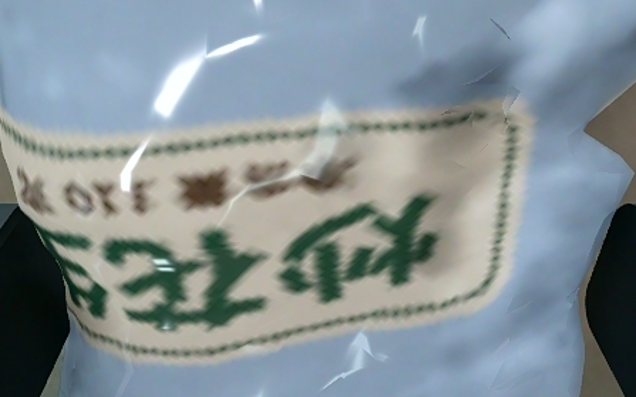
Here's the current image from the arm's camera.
Q1. Which is nearer to the camera, would you say: the spot at 130,352 or the spot at 628,154?
A1. the spot at 130,352

Q2. What distance is the spot at 527,110 from the camera at? No need to be exact.
A2. about 6 centimeters

Q3. Looking at this photo, what's the depth of the spot at 19,312? No need to be exact.
A3. about 7 centimeters

Q4. What is the distance between the camera and the spot at 633,158? No need to be exact.
A4. about 18 centimeters

Q5. distance camera the spot at 53,150
No need to be exact.
A5. about 6 centimeters

Q6. So how far away from us is the spot at 339,349 in this picture? No need to be exact.
A6. about 8 centimeters

Q7. Using depth, how far is the spot at 527,110 from the spot at 339,349? No need to be exact.
A7. about 4 centimeters

